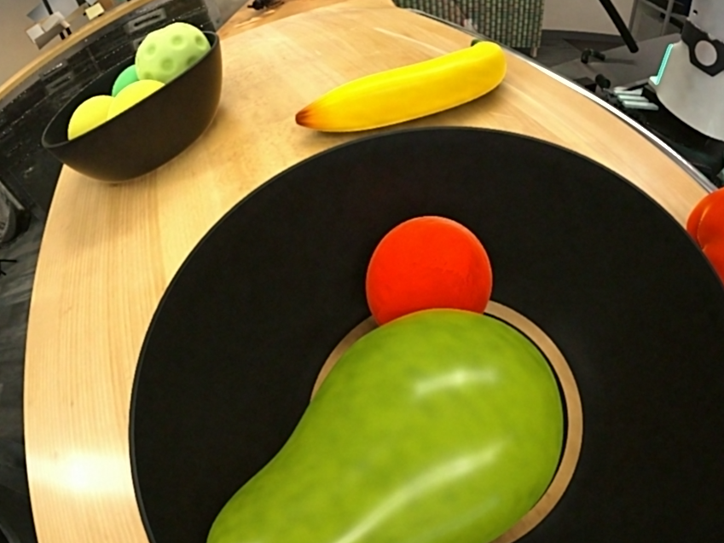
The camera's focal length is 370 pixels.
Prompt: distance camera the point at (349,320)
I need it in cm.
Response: 15.1

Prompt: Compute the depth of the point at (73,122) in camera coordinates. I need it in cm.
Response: 21.2

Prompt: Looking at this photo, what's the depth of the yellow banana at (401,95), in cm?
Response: 20.5

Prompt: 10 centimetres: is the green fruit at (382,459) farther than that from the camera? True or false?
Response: false

